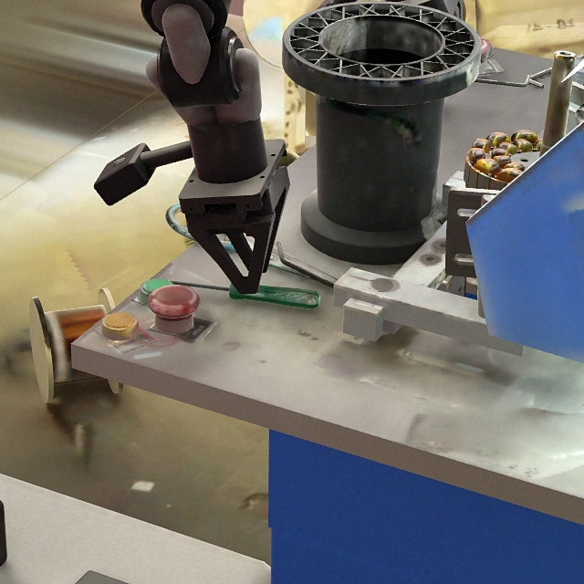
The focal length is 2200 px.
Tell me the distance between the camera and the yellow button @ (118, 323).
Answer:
1.71 metres.
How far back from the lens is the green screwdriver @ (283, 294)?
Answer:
1.75 metres.
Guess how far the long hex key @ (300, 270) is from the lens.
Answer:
1.80 metres.
